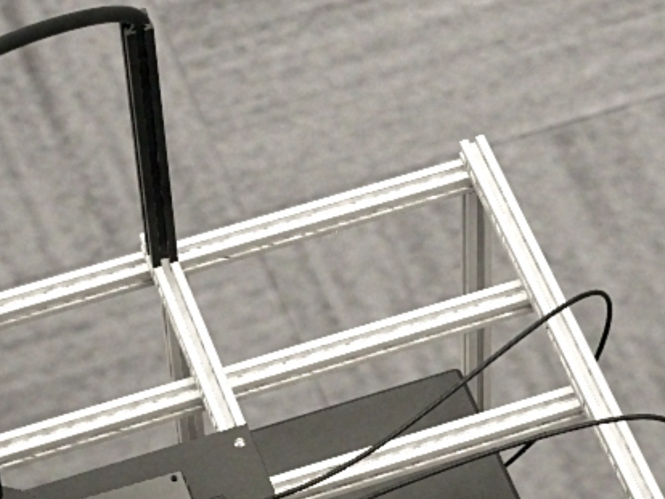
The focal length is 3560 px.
Question: How far would I have to move to get from the spot at (599, 384) to the spot at (535, 448) in a straight line in metres? A rough figure will do. Answer in JSON.
Answer: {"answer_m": 0.7}

Question: Now find how far the spot at (630, 230) is from the spot at (179, 462). Give it in metres. A rough figure will do. Answer in JSON.
Answer: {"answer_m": 1.0}

Question: What's the camera's distance to the spot at (532, 478) in metres? A rough figure will do. Answer in JSON.
Answer: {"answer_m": 3.2}

Question: Can you tell how far the spot at (412, 488) is from the camera in metres? A rough figure will do. Answer in JSON.
Answer: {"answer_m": 2.8}

